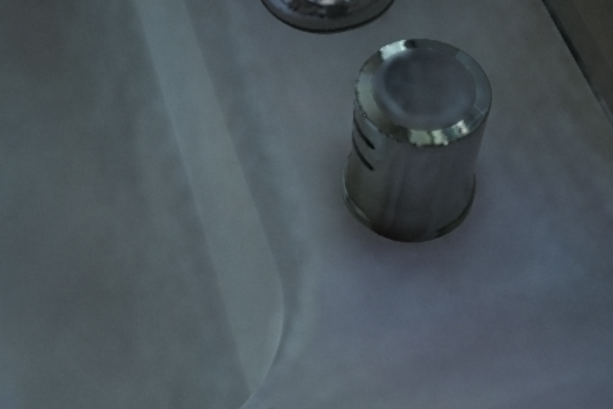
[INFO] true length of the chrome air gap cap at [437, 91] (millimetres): 67
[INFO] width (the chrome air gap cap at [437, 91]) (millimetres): 39
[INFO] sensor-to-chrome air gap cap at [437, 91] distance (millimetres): 280
